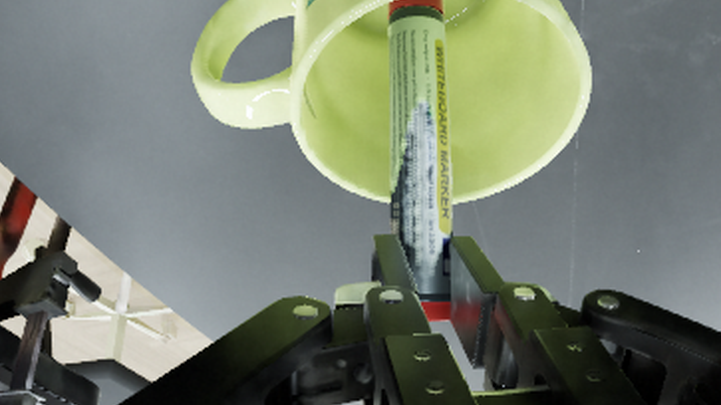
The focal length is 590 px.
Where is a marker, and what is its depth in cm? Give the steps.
Position in the image: (418, 106)
Opposite edges: (389, 164), (450, 162)
Apparent size = sqrt((450 - 389)^2 + (164 - 162)^2) = 61 px
Physical size ≈ 1.7 cm
Depth = focal length * physical size / apparent size = 590 * 1.7 / 61 = 16.4 cm
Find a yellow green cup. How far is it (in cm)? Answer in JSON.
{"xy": [495, 8], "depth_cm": 22.5}
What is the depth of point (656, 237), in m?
0.392
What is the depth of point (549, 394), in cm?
9.2
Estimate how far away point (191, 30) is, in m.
0.248
